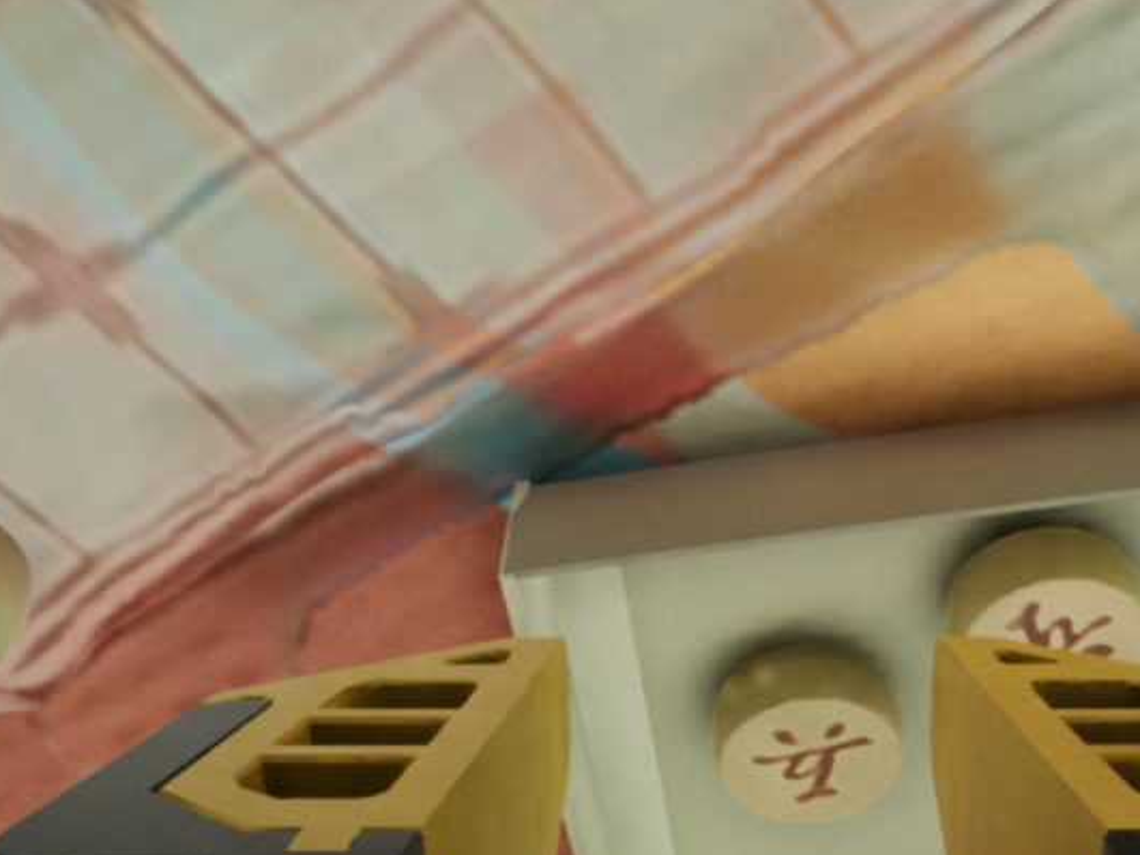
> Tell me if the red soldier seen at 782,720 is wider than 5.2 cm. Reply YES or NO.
NO
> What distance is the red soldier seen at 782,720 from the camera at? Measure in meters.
0.22
